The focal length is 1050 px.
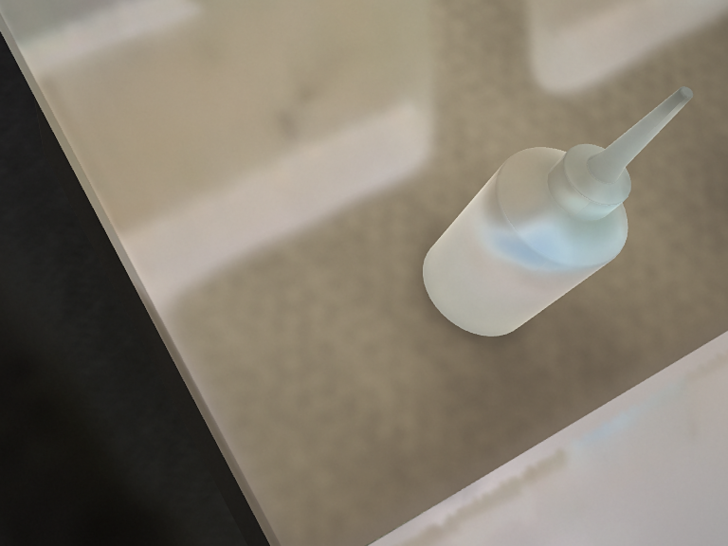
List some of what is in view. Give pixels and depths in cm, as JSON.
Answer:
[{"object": "glue bottle", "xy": [530, 239], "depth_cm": 42.6}]

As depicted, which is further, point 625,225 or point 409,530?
point 625,225

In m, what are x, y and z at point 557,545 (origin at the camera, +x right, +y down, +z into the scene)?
(0.063, 0.088, 0.337)

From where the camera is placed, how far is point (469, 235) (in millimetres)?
468

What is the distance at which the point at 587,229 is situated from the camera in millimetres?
419

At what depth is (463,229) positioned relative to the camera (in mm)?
475

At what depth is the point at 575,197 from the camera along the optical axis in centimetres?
40.4

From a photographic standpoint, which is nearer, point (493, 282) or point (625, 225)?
point (625, 225)

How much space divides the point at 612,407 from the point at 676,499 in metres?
0.037

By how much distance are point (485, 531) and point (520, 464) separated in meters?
0.025

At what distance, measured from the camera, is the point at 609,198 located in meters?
0.401

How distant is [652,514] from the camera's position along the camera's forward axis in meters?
0.347

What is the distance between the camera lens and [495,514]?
337 mm

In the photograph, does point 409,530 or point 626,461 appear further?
point 626,461

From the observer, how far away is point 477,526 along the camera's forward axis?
1.097 feet

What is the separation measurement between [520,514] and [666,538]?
2.00 inches

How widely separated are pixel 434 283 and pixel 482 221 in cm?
7.7

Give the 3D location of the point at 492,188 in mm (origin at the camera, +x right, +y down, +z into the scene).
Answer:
(54, -36, 440)
